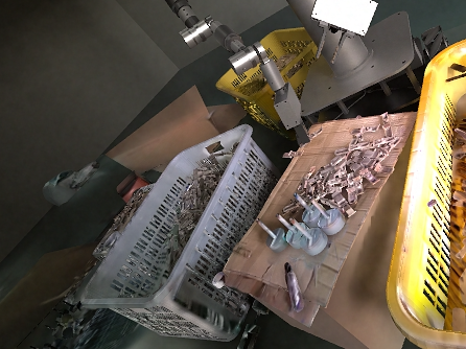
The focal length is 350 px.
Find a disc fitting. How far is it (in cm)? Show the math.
Position in the image: (312, 238)
Edge pixels: (290, 217), (322, 250)
Apparent size = sqrt((322 - 290)^2 + (250 - 217)^2) = 46 px
Actual size ≈ 10.1 cm
Depth = focal length * actual size / apparent size = 350 * 10.1 / 46 = 76.8 cm
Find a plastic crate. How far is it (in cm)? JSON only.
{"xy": [202, 218], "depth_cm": 118.0}
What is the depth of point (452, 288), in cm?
72.1
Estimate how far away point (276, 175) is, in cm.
158.7
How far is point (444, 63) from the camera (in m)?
0.991
